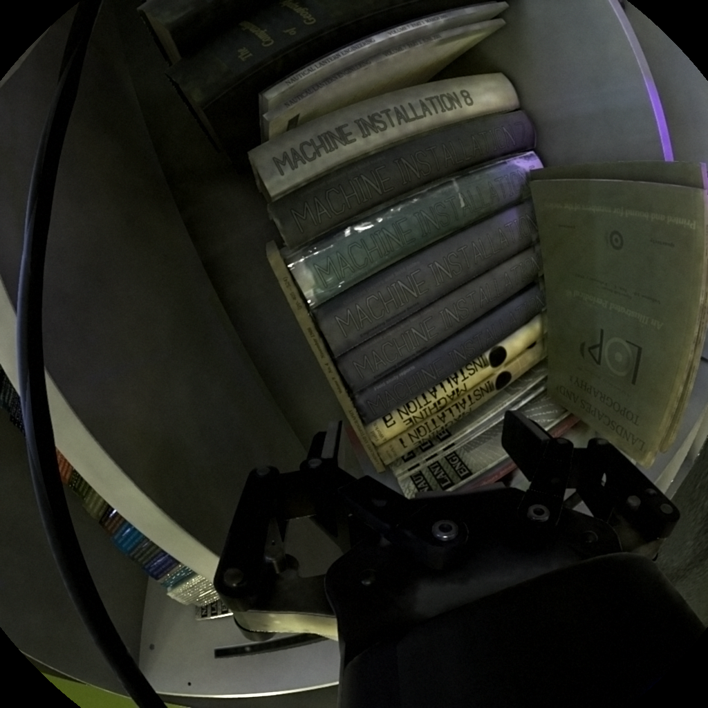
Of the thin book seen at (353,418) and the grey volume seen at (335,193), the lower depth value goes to the grey volume.
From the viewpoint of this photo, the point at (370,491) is 3 inches away.
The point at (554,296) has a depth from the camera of 10 inches.
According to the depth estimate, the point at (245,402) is 12 inches from the camera.
